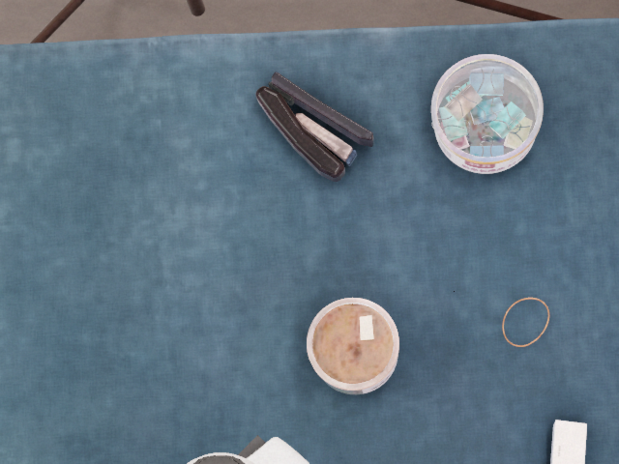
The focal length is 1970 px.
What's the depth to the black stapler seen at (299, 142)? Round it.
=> 6 feet
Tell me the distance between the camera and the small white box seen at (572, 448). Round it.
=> 6 feet
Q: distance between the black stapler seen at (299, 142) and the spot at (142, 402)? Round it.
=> 1 foot
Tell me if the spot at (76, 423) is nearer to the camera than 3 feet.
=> No
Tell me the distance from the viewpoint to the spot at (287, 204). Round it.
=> 6 feet
